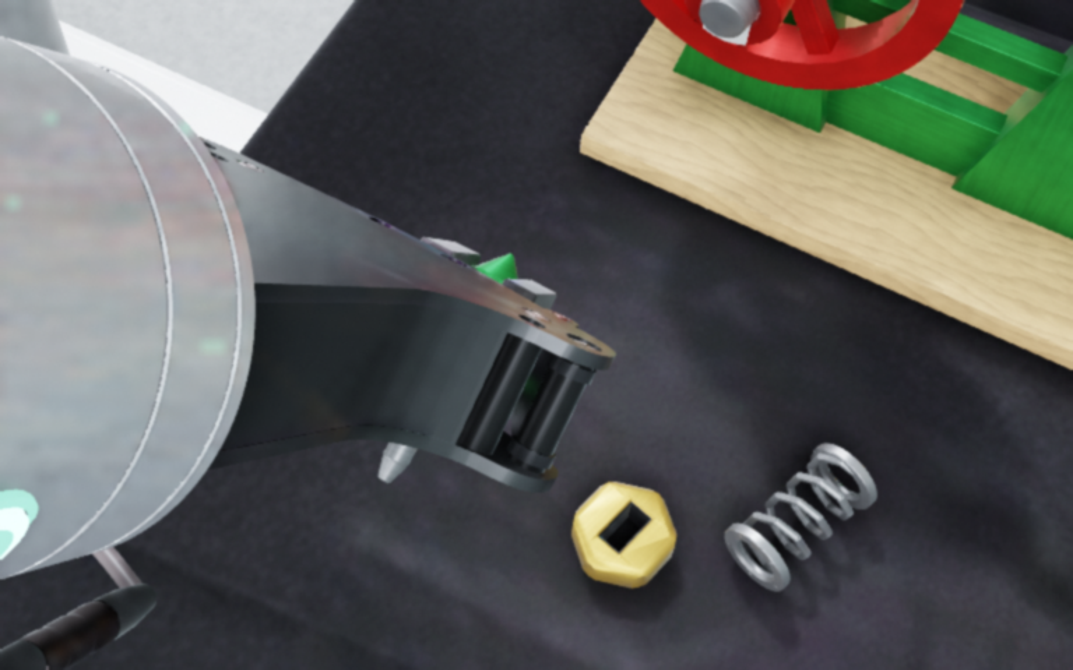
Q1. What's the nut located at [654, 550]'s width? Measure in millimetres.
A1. 28 mm

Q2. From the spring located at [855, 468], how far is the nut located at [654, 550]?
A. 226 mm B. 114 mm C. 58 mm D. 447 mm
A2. C

